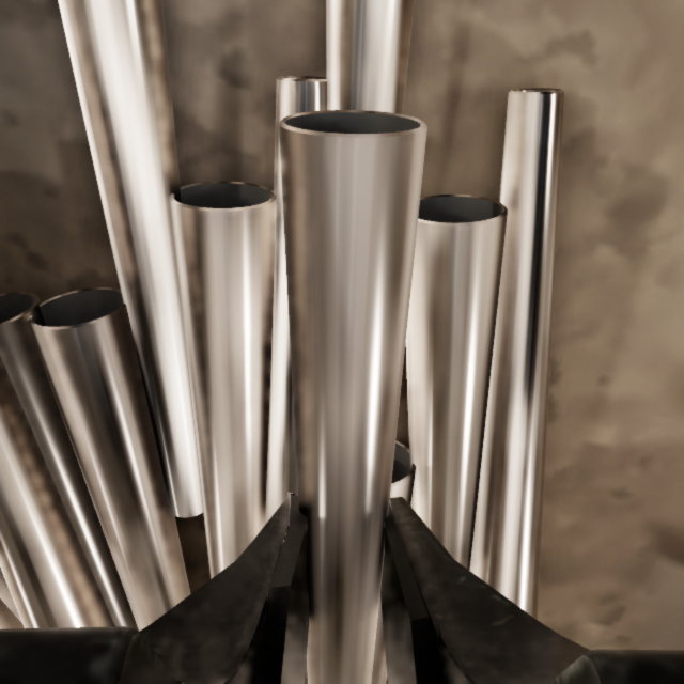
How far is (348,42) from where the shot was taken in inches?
4.96

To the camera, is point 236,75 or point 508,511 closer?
point 236,75

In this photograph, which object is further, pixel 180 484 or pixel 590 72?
pixel 180 484

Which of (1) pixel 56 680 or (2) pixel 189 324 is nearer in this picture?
(1) pixel 56 680

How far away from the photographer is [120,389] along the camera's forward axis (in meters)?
0.152

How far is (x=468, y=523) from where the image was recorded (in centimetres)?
17.1

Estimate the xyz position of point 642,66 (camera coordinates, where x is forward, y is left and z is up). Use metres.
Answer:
(0.142, -0.059, 0.054)

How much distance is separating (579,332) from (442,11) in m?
0.076

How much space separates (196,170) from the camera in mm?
149

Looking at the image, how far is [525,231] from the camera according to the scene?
143 millimetres

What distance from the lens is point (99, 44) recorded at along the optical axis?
0.404 feet

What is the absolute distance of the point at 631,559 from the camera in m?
0.192

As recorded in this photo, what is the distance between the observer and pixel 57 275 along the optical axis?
158 millimetres

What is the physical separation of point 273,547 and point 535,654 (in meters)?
0.049

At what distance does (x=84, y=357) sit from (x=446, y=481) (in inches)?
3.25

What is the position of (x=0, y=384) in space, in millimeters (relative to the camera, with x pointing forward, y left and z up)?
(139, 66, -8)

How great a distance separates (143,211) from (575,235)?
3.55 inches
